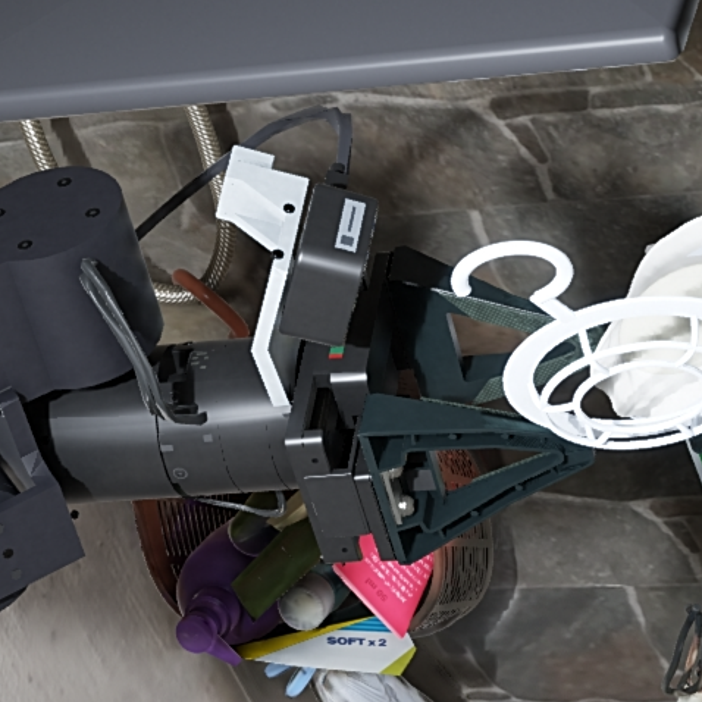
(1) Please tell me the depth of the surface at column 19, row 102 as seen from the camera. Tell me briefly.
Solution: Approximately 0.77m.
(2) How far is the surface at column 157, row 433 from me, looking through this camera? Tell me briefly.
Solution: Its depth is about 1.04m.
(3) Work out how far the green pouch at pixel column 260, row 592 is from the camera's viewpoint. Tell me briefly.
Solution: Depth: 1.55m.
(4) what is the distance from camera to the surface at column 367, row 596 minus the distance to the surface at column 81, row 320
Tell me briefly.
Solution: by 0.52m
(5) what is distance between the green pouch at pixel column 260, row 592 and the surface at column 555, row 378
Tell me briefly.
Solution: Close to 0.66m.
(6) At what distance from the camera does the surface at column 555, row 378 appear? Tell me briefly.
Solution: About 0.91m.
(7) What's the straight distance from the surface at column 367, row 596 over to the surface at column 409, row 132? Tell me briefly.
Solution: About 0.25m apart.
